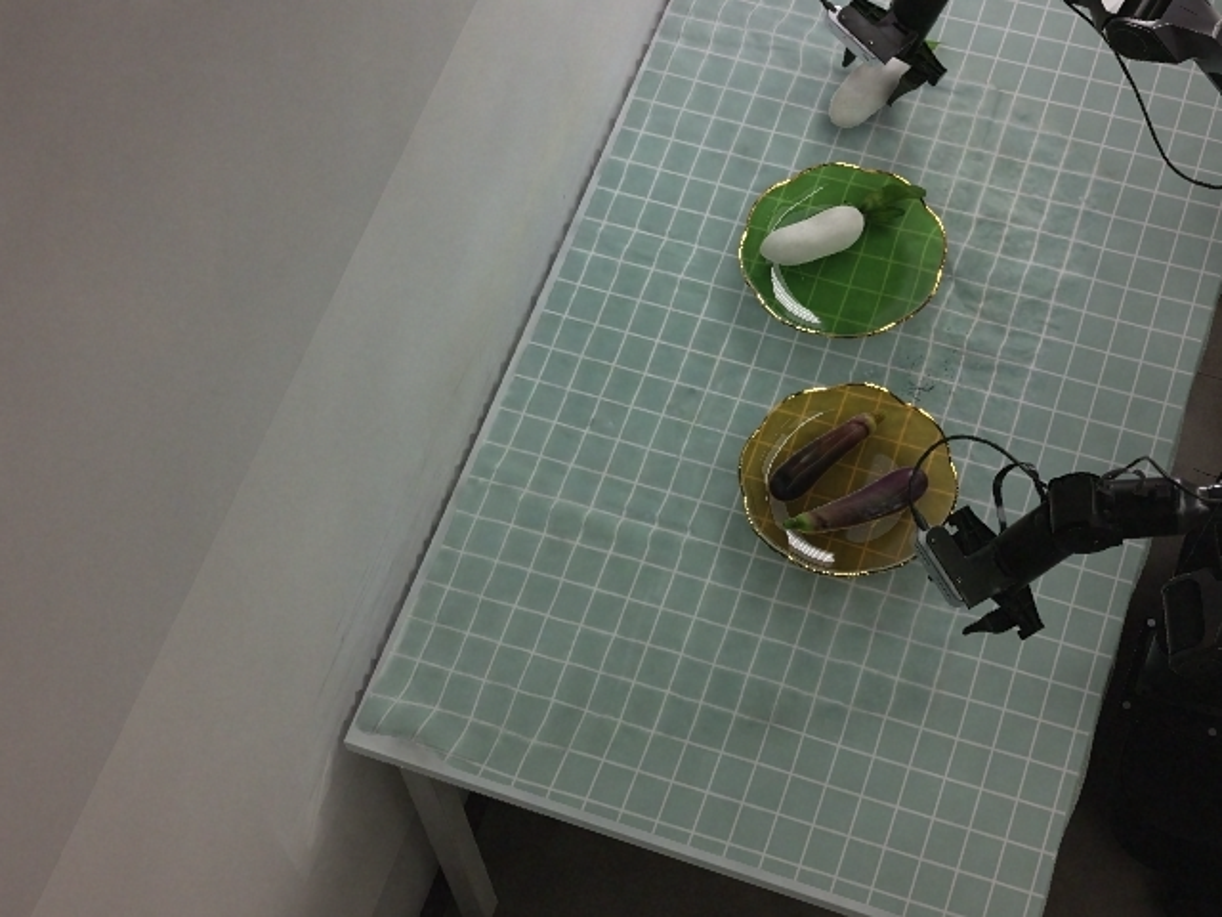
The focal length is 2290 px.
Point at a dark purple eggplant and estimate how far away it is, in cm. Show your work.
Location: (804, 469)
Opposite edges: (773, 497), (866, 412)
Size in the image = sqrt((866 - 773)**2 + (497 - 412)**2) = 126 px
Actual size ~ 15.1 cm
Distance = focal length * actual size / size in the image = 2290 * 15.1 / 126 = 274.4 cm
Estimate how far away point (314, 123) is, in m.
1.99
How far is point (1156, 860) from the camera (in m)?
3.08
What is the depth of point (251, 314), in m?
1.97
